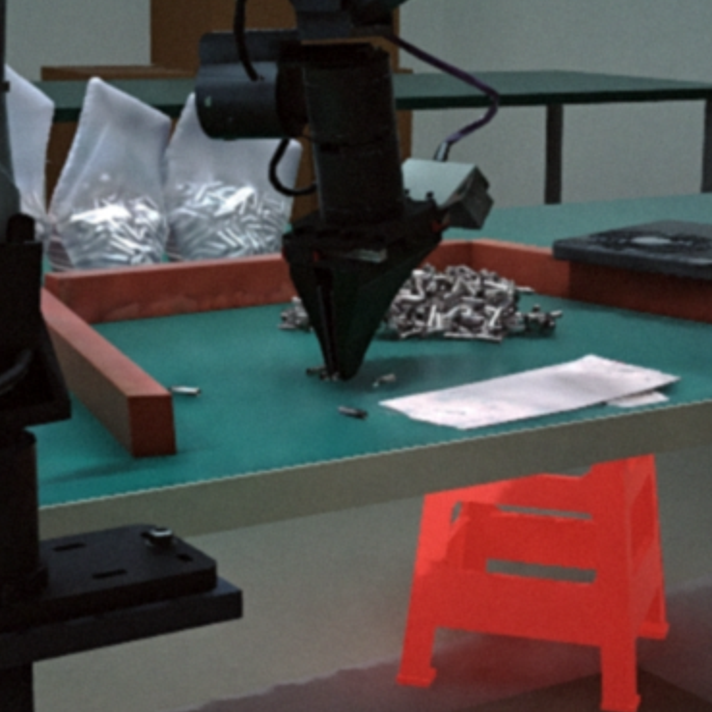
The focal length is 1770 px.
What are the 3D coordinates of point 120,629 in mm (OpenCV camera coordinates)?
(-93, 108, 704)

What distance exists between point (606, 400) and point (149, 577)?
1.594ft

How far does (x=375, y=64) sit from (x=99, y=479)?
0.33 meters

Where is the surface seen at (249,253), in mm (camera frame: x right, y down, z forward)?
(-91, -88, 1521)

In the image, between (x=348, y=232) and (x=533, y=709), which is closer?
(x=348, y=232)

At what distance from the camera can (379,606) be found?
2.87 metres

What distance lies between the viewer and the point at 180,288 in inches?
55.38

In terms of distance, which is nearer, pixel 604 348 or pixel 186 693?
pixel 604 348

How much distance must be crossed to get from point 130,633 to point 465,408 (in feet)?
1.45

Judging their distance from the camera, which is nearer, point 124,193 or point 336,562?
point 124,193

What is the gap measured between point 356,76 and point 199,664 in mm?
1656

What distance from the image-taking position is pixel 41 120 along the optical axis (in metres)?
1.47

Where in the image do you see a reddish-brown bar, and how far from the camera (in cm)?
(128, 388), 100.5 cm

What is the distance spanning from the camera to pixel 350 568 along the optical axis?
305.6 centimetres

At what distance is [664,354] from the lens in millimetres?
1286

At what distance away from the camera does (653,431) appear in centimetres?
112.6

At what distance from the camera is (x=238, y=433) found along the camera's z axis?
1.05m

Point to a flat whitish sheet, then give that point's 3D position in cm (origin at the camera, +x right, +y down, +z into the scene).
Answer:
[489,404], at (8.4, 3.0, 112.0)

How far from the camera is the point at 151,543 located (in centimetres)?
74.9
